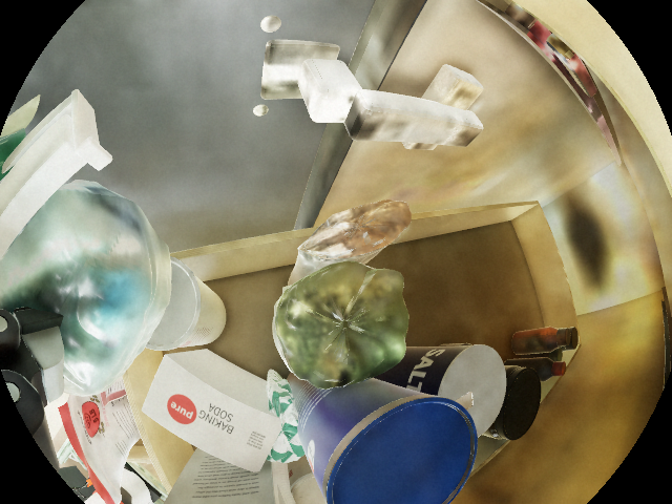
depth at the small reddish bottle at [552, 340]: 0.261 m
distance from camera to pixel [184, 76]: 0.069 m
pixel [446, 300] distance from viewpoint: 0.329 m
